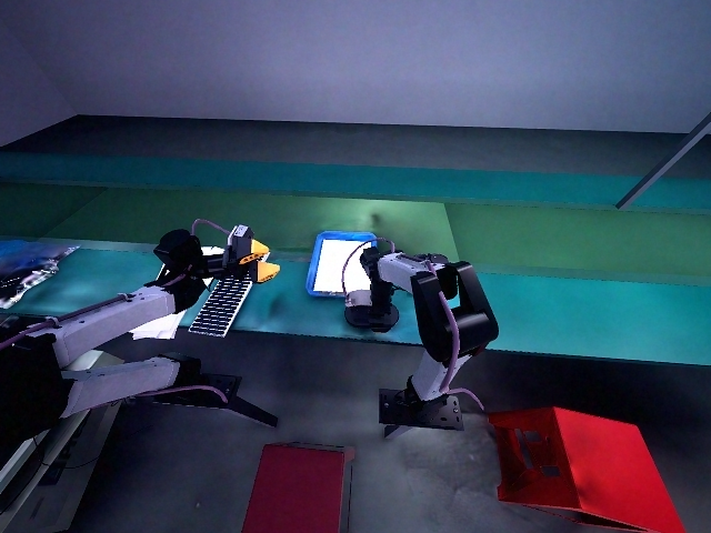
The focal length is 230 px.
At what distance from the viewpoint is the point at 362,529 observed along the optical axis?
977 mm

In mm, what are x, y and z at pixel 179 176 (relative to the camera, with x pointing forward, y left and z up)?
(1351, 1021, 525)

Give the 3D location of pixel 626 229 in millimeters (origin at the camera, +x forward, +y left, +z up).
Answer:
(1061, -1231, 169)

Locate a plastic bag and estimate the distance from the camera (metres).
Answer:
(32,257), 0.917 metres

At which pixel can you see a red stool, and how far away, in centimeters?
(301, 473), 74.2 centimeters

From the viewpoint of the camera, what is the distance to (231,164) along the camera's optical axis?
1435mm

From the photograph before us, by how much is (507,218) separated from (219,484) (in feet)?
5.971

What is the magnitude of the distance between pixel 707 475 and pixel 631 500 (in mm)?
926

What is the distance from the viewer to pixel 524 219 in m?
1.105

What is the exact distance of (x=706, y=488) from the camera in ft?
3.470

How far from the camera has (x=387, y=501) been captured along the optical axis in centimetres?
102.9

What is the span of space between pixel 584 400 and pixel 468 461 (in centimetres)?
76.6

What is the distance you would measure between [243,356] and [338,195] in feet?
3.672

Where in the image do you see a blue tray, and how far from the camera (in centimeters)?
(312, 278), 86.9 centimeters

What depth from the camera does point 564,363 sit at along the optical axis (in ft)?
4.612

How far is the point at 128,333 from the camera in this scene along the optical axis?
5.001ft

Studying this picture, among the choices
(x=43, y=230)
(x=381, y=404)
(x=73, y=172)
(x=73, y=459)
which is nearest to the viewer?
(x=381, y=404)

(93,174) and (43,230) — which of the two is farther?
(93,174)

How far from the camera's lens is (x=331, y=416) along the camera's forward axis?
48.46 inches

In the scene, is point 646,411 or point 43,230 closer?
point 43,230
